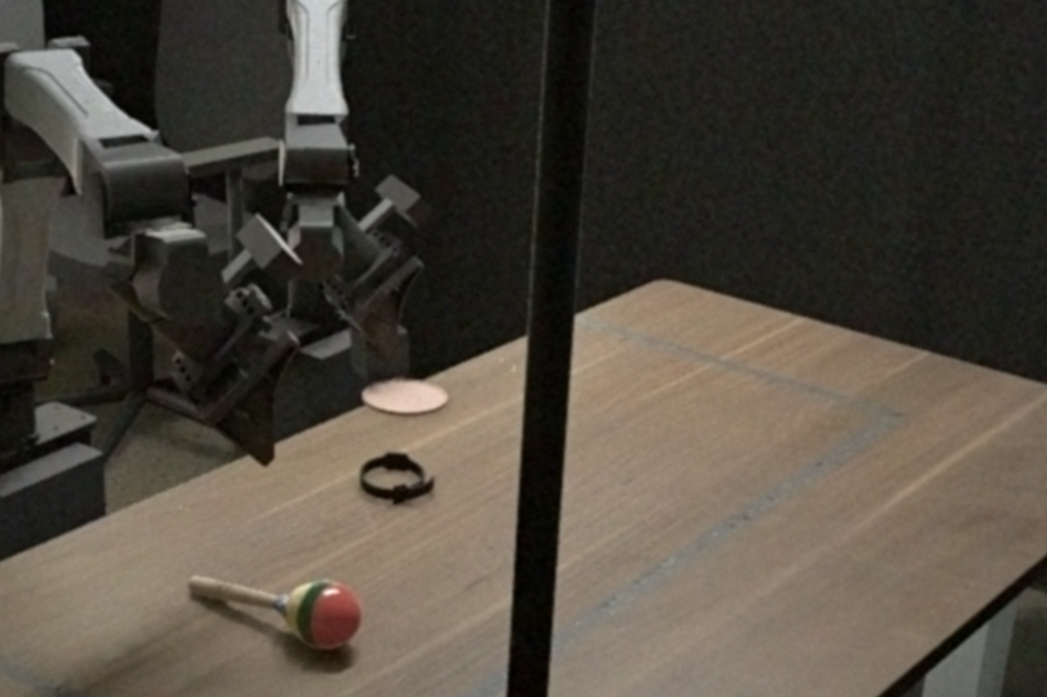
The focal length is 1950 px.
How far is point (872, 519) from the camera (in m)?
1.967
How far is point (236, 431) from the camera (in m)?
1.635
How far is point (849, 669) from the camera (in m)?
1.690
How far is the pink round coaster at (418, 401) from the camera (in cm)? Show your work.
Real span ≈ 9.5 cm
Edge pixels: (362, 398), (447, 398)
Span in the image = 447 - 362 = 85 px
Distance from the camera = focal length * real span / span in the image = 1950 * 9.5 / 85 = 217.9 cm
